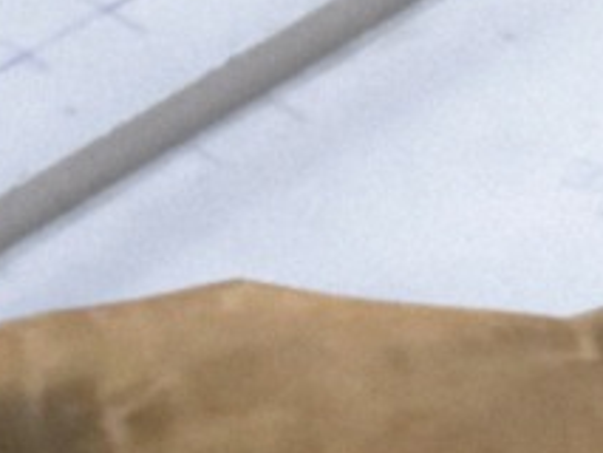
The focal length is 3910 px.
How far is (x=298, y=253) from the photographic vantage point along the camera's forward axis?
20.73 inches

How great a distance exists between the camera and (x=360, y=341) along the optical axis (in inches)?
18.08

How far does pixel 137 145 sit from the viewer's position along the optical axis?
539mm

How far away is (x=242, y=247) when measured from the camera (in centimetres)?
52.8

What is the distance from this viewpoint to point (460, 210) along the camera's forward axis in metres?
0.534

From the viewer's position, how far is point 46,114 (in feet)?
1.811

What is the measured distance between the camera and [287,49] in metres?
0.556

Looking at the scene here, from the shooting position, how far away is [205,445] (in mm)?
450

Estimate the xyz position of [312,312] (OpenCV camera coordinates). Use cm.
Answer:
(0.1, 1.0, 46.4)

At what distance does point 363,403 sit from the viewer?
0.451m
